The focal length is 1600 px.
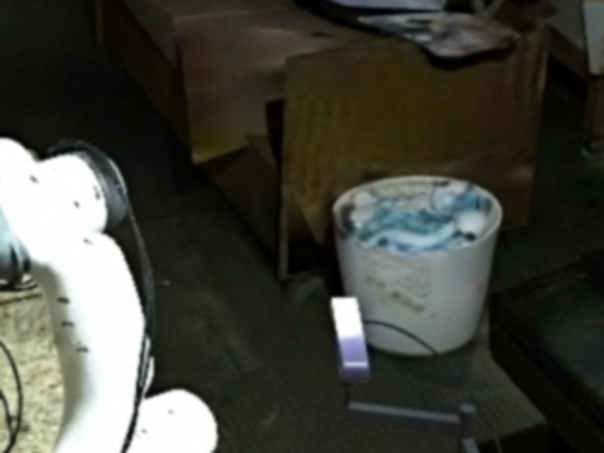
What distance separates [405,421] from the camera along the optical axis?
2.114 meters

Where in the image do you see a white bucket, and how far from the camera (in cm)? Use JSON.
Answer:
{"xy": [392, 231], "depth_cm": 405.4}

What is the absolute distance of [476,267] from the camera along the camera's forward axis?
4.038 m

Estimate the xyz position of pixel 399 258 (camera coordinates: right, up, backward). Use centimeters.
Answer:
(23.9, -7.8, -394.1)

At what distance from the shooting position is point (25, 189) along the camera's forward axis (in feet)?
6.040

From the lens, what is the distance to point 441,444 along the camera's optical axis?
3822 mm

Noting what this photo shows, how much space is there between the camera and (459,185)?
4.114 metres

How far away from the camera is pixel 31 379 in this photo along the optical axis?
2.571m

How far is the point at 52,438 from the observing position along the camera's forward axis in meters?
2.432

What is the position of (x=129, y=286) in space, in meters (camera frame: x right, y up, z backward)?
(-0.200, -0.070, -1.842)

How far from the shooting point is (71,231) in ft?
6.056
